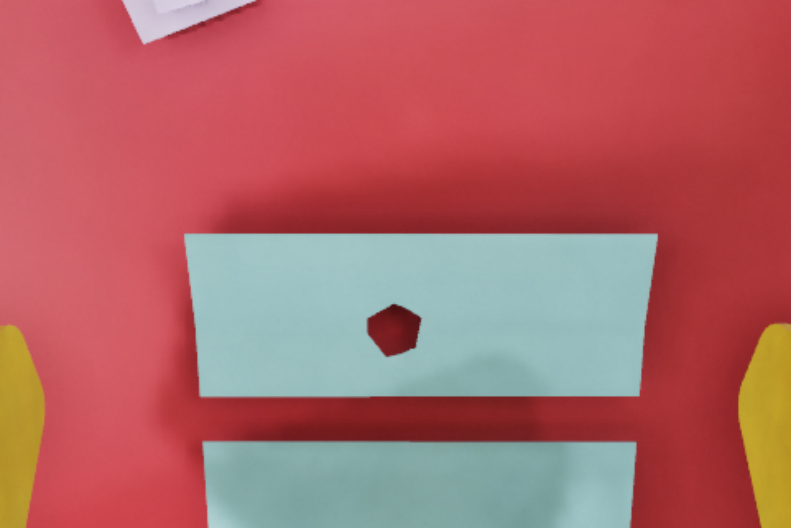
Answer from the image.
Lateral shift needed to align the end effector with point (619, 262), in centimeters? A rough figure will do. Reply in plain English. To line the gripper up with point (619, 262), it needs to move 3 cm to the right.
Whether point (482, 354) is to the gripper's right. yes
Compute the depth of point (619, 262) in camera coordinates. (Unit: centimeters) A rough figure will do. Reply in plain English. Point (619, 262) is at a depth of 11 cm.
